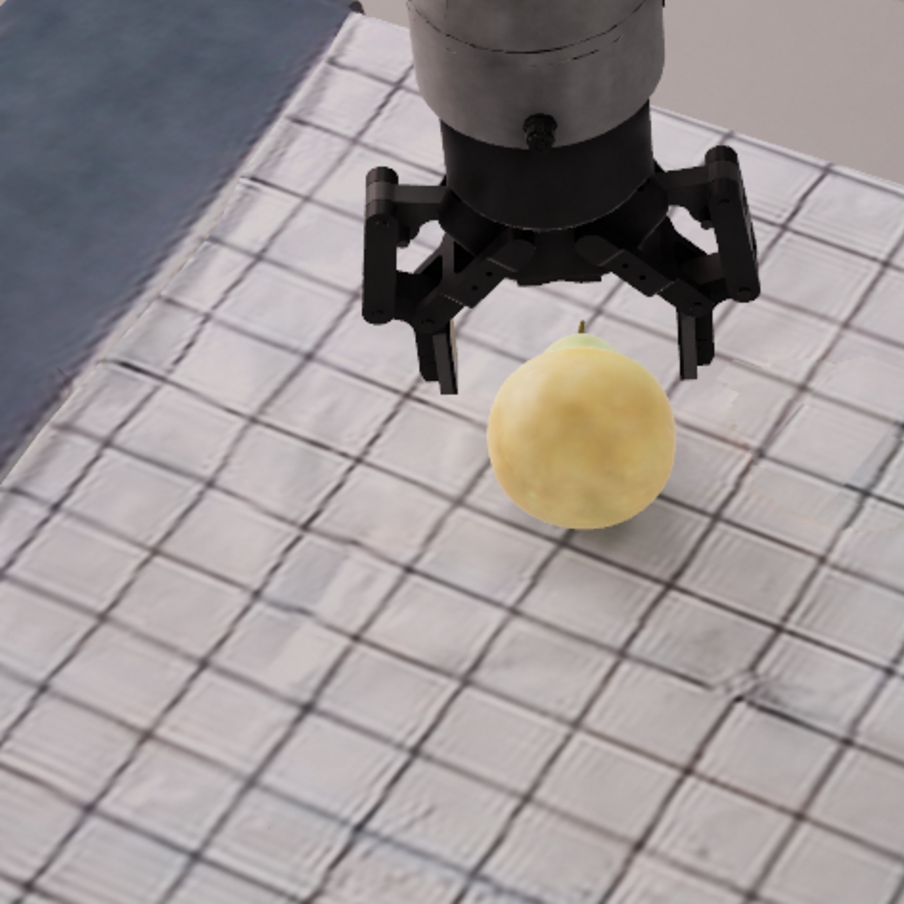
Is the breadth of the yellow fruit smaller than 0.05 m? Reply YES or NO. NO
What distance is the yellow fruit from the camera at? 1.39 m
